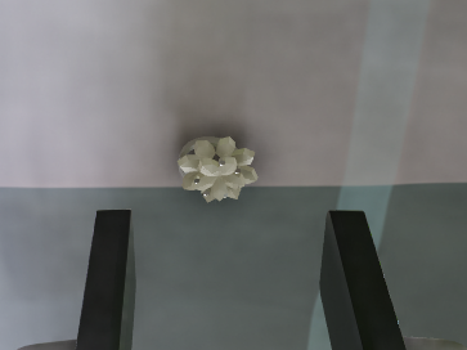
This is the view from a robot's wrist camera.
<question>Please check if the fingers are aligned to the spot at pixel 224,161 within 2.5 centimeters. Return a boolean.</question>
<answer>True</answer>
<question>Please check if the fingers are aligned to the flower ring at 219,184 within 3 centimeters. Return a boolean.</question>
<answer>True</answer>
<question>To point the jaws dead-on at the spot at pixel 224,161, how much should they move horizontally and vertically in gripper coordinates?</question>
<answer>0.001 meters right, 0.011 meters down</answer>
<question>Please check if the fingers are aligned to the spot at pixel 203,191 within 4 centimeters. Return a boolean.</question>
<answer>True</answer>
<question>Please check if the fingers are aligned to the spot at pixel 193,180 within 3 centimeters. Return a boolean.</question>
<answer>True</answer>
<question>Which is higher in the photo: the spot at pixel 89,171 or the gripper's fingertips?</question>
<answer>The spot at pixel 89,171</answer>
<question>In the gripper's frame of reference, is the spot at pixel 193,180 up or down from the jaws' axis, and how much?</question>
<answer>0.019 meters down</answer>
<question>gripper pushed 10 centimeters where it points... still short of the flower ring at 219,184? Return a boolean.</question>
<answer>False</answer>
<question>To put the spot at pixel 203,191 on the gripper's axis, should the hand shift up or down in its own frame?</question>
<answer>Down</answer>
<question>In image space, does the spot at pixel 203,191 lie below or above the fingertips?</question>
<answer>Above</answer>
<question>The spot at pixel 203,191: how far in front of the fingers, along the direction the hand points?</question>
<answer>0.041 meters</answer>
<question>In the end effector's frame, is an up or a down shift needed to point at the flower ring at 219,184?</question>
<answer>Down</answer>
